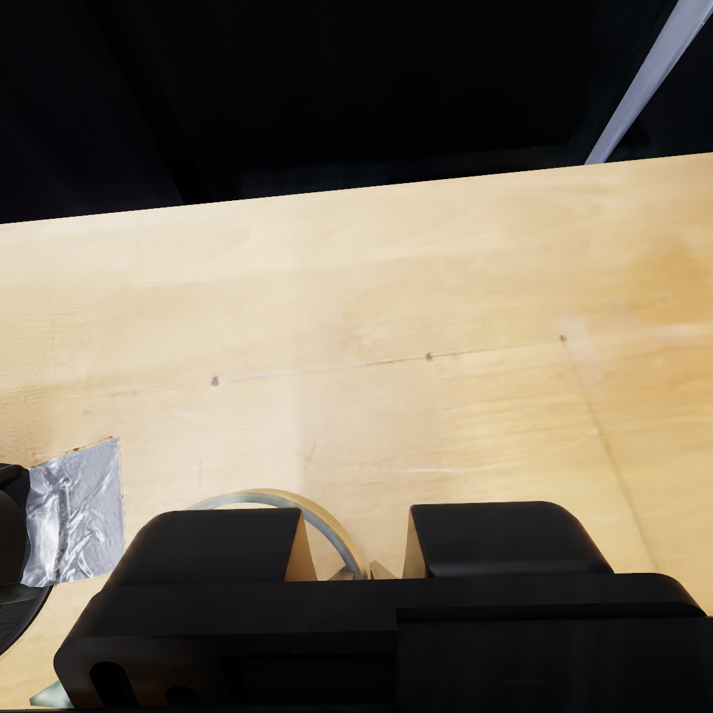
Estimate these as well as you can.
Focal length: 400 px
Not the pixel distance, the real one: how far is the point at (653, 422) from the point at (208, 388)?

It's about 266 mm.

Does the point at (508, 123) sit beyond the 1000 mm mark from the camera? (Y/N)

N

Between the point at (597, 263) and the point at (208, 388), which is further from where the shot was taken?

That's the point at (597, 263).

